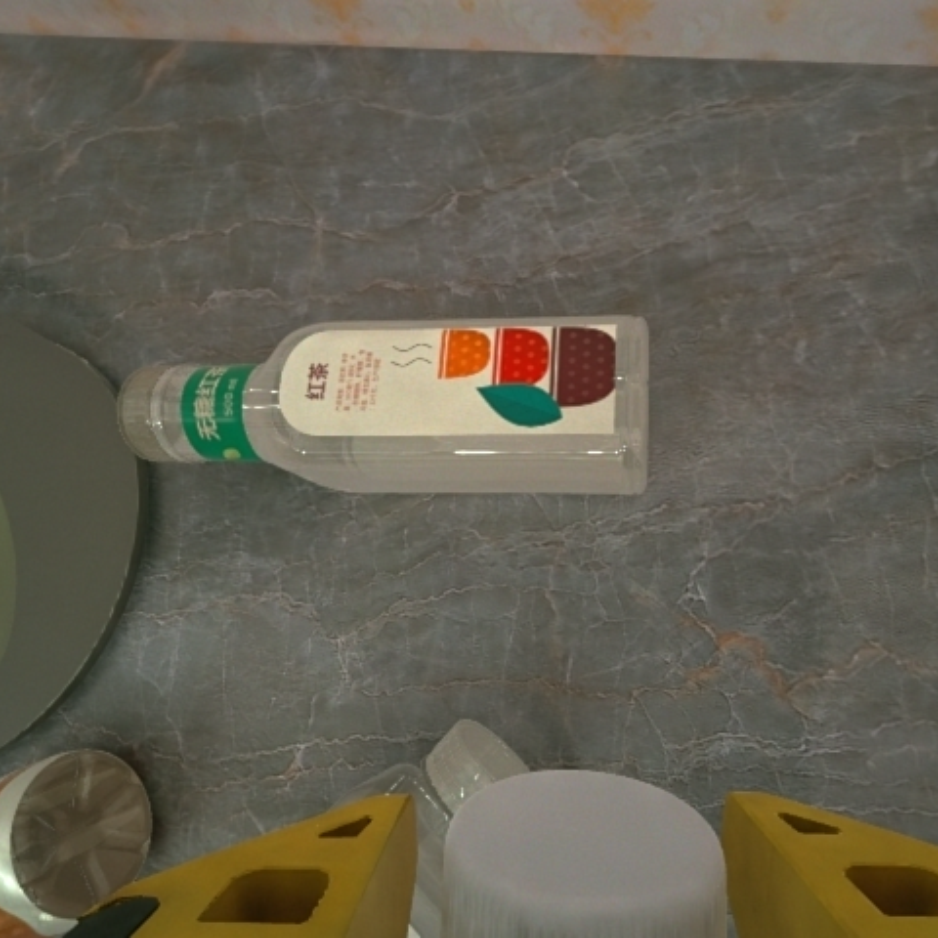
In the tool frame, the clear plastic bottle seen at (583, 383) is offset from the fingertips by 14 mm to the right, 45 mm up and 127 mm forward.
